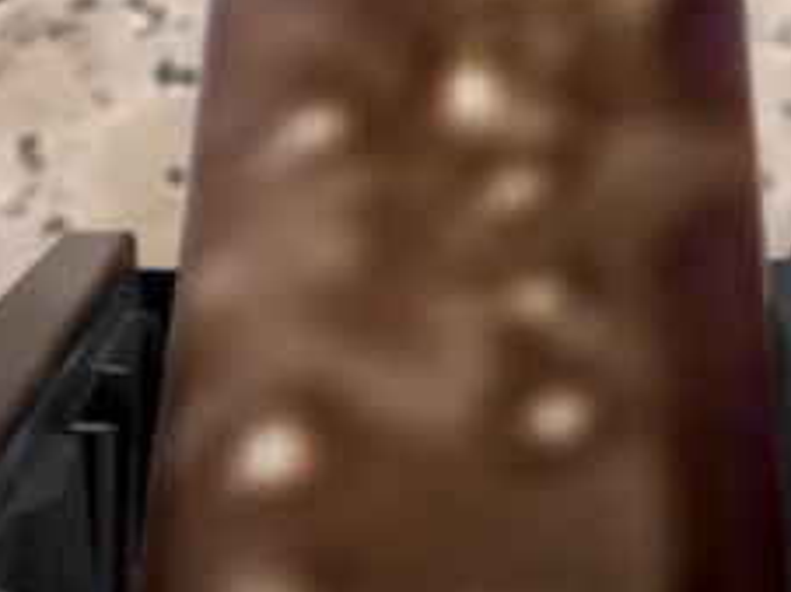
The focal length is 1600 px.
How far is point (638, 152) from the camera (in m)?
0.079
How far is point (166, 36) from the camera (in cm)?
16.5
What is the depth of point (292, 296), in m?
0.075
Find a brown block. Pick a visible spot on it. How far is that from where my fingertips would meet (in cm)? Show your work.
Where the fingertips would meet: at (458, 418), depth ≈ 8.6 cm
Brown block: at (463, 124), depth ≈ 7.9 cm
Forward = object depth − fingertip depth = 7.9 − 8.6 = -0.7 cm
Right of the fingertips ≈ 0.0 cm
Down from the fingertips ≈ -1.5 cm
Straight-line distance = √(forward² + right² + down²) = √((-0.7)² + 0.0² + (-1.5)²) = 1.7 cm
